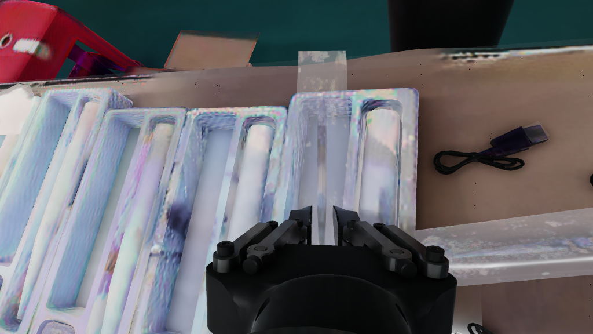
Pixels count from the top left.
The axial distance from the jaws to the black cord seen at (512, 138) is 3.1 centimetres.
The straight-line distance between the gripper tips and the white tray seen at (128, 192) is 19.5 centimetres.
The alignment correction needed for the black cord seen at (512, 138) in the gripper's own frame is 14.3 centimetres to the right and 4.9 centimetres up.
